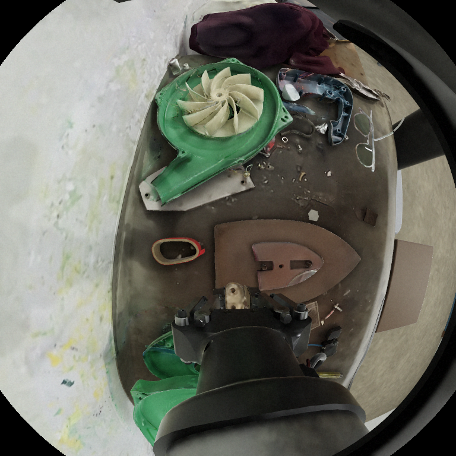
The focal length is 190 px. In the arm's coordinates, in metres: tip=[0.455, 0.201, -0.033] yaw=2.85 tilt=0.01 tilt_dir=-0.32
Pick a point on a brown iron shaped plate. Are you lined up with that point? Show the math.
Brown iron shaped plate: pixel (230, 252)
Spot straight below the gripper: (232, 276)
Offset right in the picture ≈ -0.002 m
Offset up in the picture ≈ 0.036 m
Picture right, in the arm's axes = (cos(yaw), sin(yaw)) = (cos(2.85), sin(2.85)) = (-0.958, 0.287)
Picture up, in the arm's axes = (-sin(yaw), cos(yaw)) = (-0.287, -0.958)
Move = offset right * picture right + offset up * picture up = -0.002 * (-0.958, 0.287) + 0.036 * (-0.287, -0.958) = (-0.008, -0.035) m
Goal = tip + move = (0.455, 0.201) + (-0.008, -0.035) = (0.447, 0.166) m
Distance to move = sqrt((-0.008)^2 + (-0.035)^2) = 0.036 m
Lined up (within 0.02 m)? 0.036 >= 0.02, so no
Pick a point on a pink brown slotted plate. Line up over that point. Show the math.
Pink brown slotted plate: pixel (291, 275)
Spot straight below the gripper: (232, 276)
Offset right in the picture ≈ 0.090 m
Offset up in the picture ≈ -0.002 m
Picture right, in the arm's axes = (cos(yaw), sin(yaw)) = (cos(2.85), sin(2.85)) = (-0.958, 0.287)
Picture up, in the arm's axes = (-sin(yaw), cos(yaw)) = (-0.287, -0.958)
Move = offset right * picture right + offset up * picture up = 0.090 * (-0.958, 0.287) + (-0.002) * (-0.287, -0.958) = (-0.086, 0.028) m
Goal = tip + move = (0.455, 0.201) + (-0.086, 0.028) = (0.369, 0.229) m
Distance to move = sqrt((-0.086)^2 + 0.028^2) = 0.090 m
Lined up to begin with (within 0.02 m)? 0.090 >= 0.02, so no
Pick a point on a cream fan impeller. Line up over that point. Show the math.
Cream fan impeller: pixel (247, 96)
Spot straight below the gripper: (232, 276)
Offset right in the picture ≈ 0.031 m
Offset up in the picture ≈ 0.280 m
Picture right, in the arm's axes = (cos(yaw), sin(yaw)) = (cos(2.85), sin(2.85)) = (-0.958, 0.287)
Picture up, in the arm's axes = (-sin(yaw), cos(yaw)) = (-0.287, -0.958)
Move = offset right * picture right + offset up * picture up = 0.031 * (-0.958, 0.287) + 0.280 * (-0.287, -0.958) = (-0.110, -0.259) m
Goal = tip + move = (0.455, 0.201) + (-0.110, -0.259) = (0.345, -0.058) m
Distance to move = sqrt((-0.110)^2 + (-0.259)^2) = 0.281 m
Lined up to begin with (within 0.02 m)? 0.281 >= 0.02, so no
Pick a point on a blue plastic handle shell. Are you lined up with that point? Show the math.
Blue plastic handle shell: pixel (310, 86)
Spot straight below the gripper: (232, 276)
Offset right in the picture ≈ 0.167 m
Offset up in the picture ≈ 0.351 m
Picture right, in the arm's axes = (cos(yaw), sin(yaw)) = (cos(2.85), sin(2.85)) = (-0.958, 0.287)
Picture up, in the arm's axes = (-sin(yaw), cos(yaw)) = (-0.287, -0.958)
Move = offset right * picture right + offset up * picture up = 0.167 * (-0.958, 0.287) + 0.351 * (-0.287, -0.958) = (-0.261, -0.288) m
Goal = tip + move = (0.455, 0.201) + (-0.261, -0.288) = (0.194, -0.087) m
Distance to move = sqrt((-0.261)^2 + (-0.288)^2) = 0.389 m
Lined up (within 0.02 m)? 0.389 >= 0.02, so no
